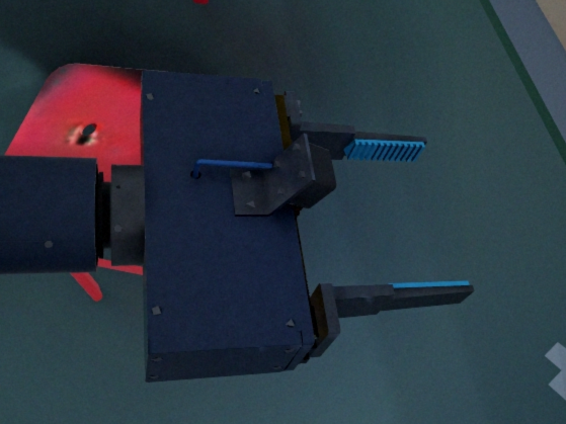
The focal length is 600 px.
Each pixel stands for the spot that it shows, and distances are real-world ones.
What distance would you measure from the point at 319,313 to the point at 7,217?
0.147 meters

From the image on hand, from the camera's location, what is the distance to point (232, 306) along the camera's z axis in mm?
269

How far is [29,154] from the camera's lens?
1041 mm

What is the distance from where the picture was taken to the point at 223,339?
0.260 meters

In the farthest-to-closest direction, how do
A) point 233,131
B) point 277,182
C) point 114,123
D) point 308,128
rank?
point 114,123 > point 308,128 > point 233,131 > point 277,182

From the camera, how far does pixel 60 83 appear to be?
43.63 inches

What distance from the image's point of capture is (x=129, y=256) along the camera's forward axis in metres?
0.290

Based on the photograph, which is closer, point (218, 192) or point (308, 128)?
point (218, 192)

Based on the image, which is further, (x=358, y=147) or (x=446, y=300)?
(x=358, y=147)

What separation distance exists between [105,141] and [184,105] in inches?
29.18

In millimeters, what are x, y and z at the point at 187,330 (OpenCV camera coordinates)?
(-41, 51, 259)

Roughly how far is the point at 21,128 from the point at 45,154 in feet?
0.278

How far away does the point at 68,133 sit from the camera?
1.048 meters

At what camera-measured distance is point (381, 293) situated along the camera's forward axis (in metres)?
0.299

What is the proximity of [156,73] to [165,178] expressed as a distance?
0.070 metres

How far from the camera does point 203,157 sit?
0.308m

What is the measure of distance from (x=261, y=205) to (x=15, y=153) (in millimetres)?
880

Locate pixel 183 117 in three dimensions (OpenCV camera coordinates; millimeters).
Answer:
(-52, -50, 319)

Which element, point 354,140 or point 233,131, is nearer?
point 233,131

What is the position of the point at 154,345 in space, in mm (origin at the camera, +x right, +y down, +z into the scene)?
(-54, 56, 252)

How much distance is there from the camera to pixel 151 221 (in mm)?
282

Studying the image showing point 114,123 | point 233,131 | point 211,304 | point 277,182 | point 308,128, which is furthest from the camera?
point 114,123
